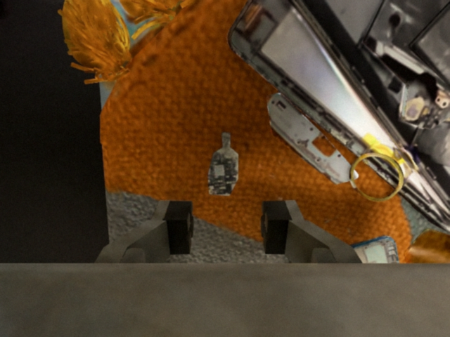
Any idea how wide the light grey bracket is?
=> 1.7cm
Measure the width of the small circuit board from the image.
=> 1.5cm
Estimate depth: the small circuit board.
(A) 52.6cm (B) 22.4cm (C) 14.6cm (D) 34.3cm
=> (C) 14.6cm
